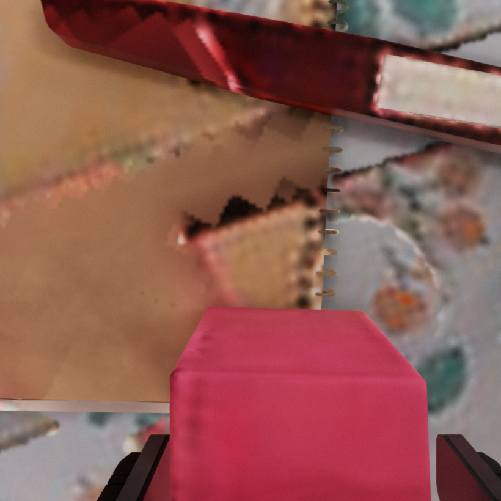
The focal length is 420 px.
What's the distance between the gripper's fingertips and pixel (x=112, y=212)?

11.9 cm

how much further forward from the fingertips to pixel (x=217, y=36)

2.1 cm

Please say if pixel (x=217, y=36) is on the left or right of the tool.

left

